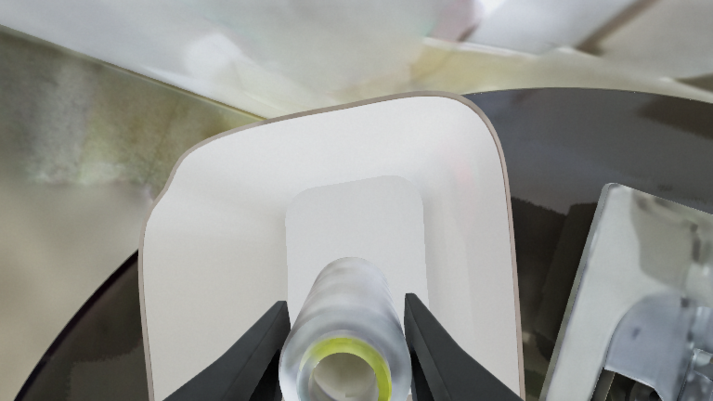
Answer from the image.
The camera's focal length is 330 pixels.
* **the white thread spool @ (342, 342) range from camera:** 8.7 cm
* **farther one between the point at (147, 27) and the point at (567, 199):** the point at (147, 27)
* **range the point at (531, 149) to the white thread spool @ (342, 342):** 24.0 cm
* **the point at (339, 54) compared to the point at (531, 149), nearer:** the point at (531, 149)
* **the point at (98, 12) depth:** 60.8 cm
* **estimated depth of the point at (545, 52):** 28.1 cm
